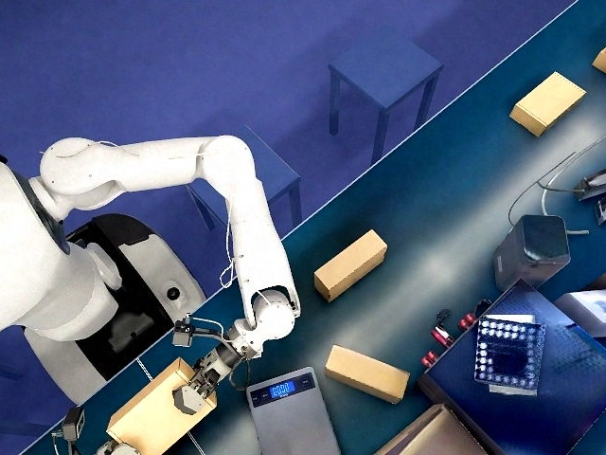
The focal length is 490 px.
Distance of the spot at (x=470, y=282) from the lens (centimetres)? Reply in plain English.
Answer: It's about 133.1 cm away.
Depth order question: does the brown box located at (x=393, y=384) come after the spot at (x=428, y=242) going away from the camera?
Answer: No
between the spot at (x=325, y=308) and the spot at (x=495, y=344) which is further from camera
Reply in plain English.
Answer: The spot at (x=325, y=308) is deeper.
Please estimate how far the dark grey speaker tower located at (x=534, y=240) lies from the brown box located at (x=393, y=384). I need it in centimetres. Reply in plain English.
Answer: Around 46.1 cm, point to point.
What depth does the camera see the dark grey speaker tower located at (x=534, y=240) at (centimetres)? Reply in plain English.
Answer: Depth: 114.9 cm.
